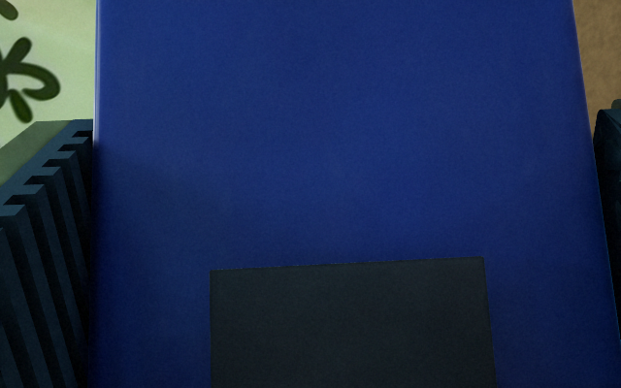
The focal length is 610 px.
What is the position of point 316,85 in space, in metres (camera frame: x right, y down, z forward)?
(0.001, -0.012, 0.067)

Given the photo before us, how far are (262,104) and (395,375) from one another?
1.24 inches

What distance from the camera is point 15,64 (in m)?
0.60

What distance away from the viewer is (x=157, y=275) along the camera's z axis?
63 millimetres

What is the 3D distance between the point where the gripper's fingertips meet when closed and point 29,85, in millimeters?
605

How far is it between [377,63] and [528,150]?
0.02 meters

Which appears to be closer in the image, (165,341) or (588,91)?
(165,341)

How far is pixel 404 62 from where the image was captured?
6.7 cm

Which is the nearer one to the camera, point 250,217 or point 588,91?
point 250,217

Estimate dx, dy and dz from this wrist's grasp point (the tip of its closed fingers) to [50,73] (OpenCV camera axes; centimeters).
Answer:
(-26.5, -12.2, 53.7)

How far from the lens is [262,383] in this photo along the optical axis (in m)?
0.06

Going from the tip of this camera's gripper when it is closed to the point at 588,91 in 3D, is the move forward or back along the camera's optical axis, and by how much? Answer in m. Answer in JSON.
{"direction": "forward", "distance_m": 0.101}

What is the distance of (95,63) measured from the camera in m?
0.07

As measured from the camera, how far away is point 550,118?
0.07 meters

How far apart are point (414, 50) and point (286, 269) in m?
0.03

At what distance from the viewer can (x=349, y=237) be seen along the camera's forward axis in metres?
0.06

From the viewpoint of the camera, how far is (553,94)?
0.07 meters

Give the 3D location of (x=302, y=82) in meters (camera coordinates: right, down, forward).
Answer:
(-0.001, -0.012, 0.067)

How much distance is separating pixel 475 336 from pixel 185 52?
0.141ft

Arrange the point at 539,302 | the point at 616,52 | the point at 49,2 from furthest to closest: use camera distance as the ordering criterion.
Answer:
the point at 49,2 > the point at 616,52 > the point at 539,302

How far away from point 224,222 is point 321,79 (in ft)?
0.06

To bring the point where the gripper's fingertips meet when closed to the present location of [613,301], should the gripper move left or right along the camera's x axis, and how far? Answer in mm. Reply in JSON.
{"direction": "right", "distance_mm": 26}

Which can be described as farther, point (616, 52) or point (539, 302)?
point (616, 52)

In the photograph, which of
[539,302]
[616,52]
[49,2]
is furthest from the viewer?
[49,2]

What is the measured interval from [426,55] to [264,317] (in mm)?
33

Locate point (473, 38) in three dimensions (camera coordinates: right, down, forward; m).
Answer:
(0.018, -0.017, 0.067)

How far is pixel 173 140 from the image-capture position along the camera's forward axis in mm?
66
